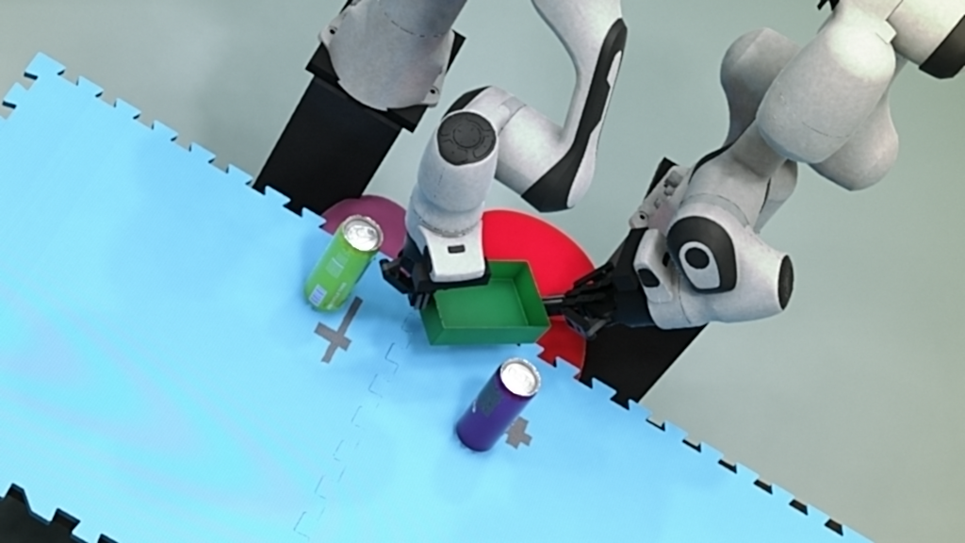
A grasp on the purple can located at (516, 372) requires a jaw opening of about 0.06 meters.
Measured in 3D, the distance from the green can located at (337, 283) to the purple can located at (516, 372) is 0.26 meters.
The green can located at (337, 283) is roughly 0.06 meters across.
